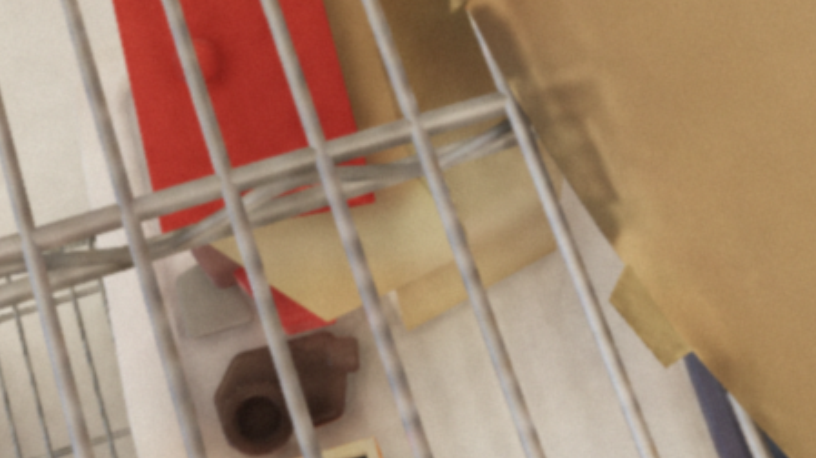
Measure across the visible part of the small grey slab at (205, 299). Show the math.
Real size ≈ 3.4 cm
Edge pixels: (180, 306), (241, 289)
Apparent size = √((241 − 180)² + (306 − 289)²) = 63 px
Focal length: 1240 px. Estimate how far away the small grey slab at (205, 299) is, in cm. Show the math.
Distance = focal length × real size ÷ apparent size = 1240 × 3.4 ÷ 63 = 66.9 cm
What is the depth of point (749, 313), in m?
0.224
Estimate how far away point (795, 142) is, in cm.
21.0
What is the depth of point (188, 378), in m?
0.670
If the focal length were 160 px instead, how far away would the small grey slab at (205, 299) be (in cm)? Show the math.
Distance = focal length × real size ÷ apparent size = 160 × 3.4 ÷ 63 = 8.6 cm
